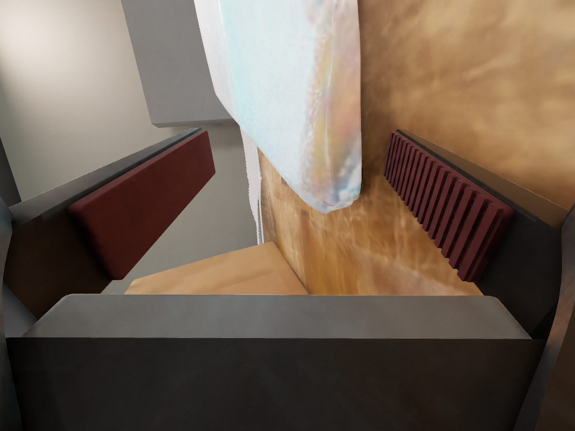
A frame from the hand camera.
(1) How far is the spot at (370, 110) from me, looking through this camera in cm? Tell me briefly.
Solution: Maybe 13.6 cm.
(2) Work out how far the spot at (313, 25) is from the camera's viewpoint. [cm] Tell me briefly.
Solution: I'd say 9.9 cm.
(3) Can you tell me whether the loose bubble wrap sheet near (254, 157) or the white bubble wrapped package near (275, 63) is closer to the camera? Tell me briefly.
Solution: It's the white bubble wrapped package.
(4) Along the viewing direction, how far away is the spot at (364, 10) in cm? Tell me briefly.
Solution: I'd say 12.2 cm.
(5) I want the depth gap: how far behind the spot at (537, 186) is the spot at (280, 23) in cm? Tell me briefly.
Solution: Roughly 4.0 cm.
(6) Given 17 cm, is the spot at (327, 203) nearer the camera than that? Reply YES or NO.
Solution: YES
